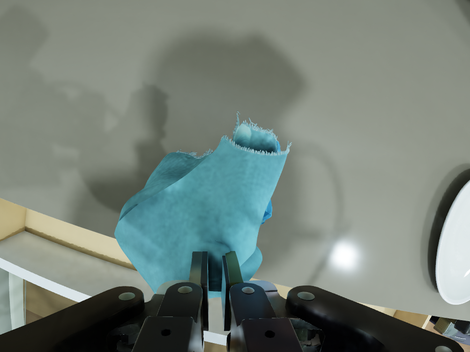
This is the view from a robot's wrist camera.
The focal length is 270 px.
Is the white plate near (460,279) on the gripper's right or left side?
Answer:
right
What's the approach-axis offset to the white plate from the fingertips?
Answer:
around 0.137 m
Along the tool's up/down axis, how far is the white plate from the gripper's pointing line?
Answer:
0.108 m down
